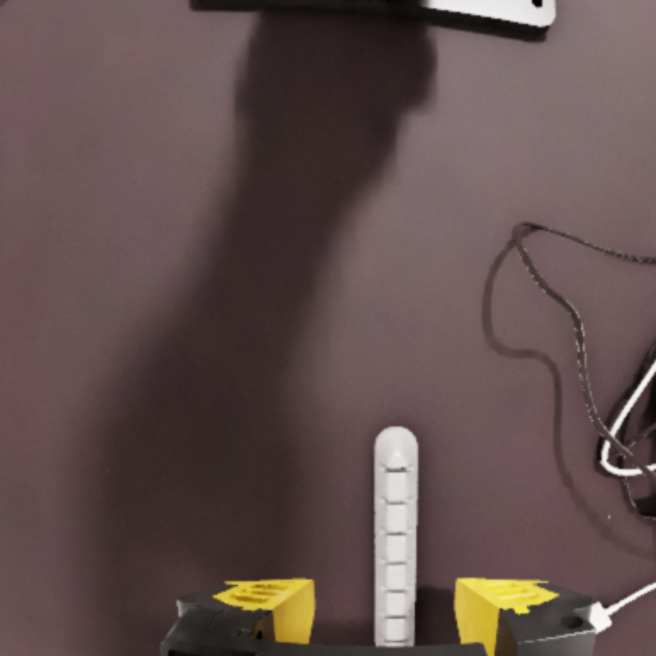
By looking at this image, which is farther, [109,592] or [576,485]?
[109,592]

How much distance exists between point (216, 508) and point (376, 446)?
0.085m

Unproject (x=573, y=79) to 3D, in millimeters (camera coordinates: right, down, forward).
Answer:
(125, -126, 211)

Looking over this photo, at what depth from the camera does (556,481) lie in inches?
8.46

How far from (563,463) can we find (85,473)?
0.238 meters

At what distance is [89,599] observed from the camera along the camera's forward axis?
23.9cm

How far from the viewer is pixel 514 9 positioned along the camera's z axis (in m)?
0.204

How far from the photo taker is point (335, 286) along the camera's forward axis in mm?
224

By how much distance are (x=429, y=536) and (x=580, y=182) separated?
0.606 feet

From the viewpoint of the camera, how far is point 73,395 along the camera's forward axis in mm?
237

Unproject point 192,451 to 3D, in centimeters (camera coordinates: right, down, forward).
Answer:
(-6.5, 6.0, 23.1)

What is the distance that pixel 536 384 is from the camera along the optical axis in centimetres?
21.6

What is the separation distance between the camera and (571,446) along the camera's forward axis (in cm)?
21.4

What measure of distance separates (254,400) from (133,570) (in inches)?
4.78

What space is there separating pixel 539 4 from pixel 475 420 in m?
0.217

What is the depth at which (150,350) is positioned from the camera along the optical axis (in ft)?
0.763

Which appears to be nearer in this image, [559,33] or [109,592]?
[559,33]

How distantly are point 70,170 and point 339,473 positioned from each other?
207 mm

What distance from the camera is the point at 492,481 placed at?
218mm

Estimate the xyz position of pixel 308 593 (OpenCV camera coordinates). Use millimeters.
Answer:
(-9, 96, 163)
